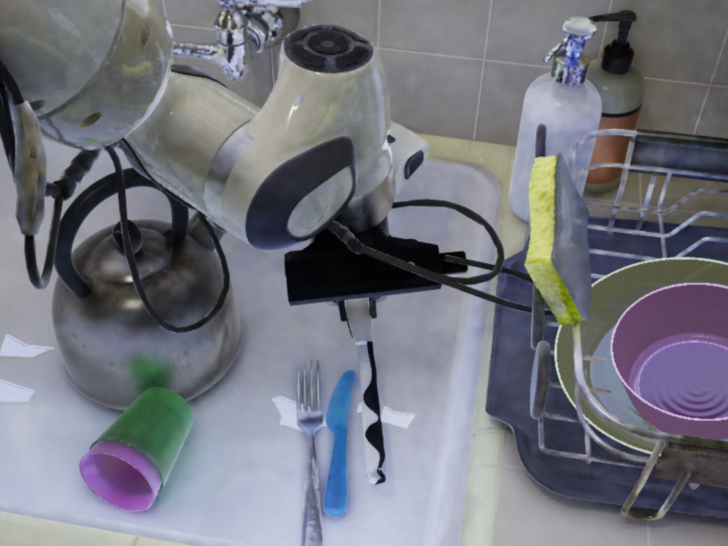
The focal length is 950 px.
How much depth separates the sponge at pixel <562, 226> from the pink cup at pixel <120, 473>, in centimeters? 25.3
Estimate how far the silver fork at pixel <313, 540> lies from the pink cup at pixel <120, 473> in the physical scene. (Unit: centimeters) 20.0
Is the spot at <599, 199> at less than 200 cm from the camera? yes
Compared with the spot at <472, 380>, is the spot at <412, 437> farther from the camera? yes
Length of the straight line joining the sponge at pixel <562, 226> and the spot at <472, 380>, in centimeters? 19.9
Looking at this photo, is the spot at <339, 134> or the silver fork at pixel <313, 540> farther from where the picture was taken? silver fork at pixel <313, 540>
Let me know the depth of the spot at <710, 17>. (Unit: centimeters) 86.3
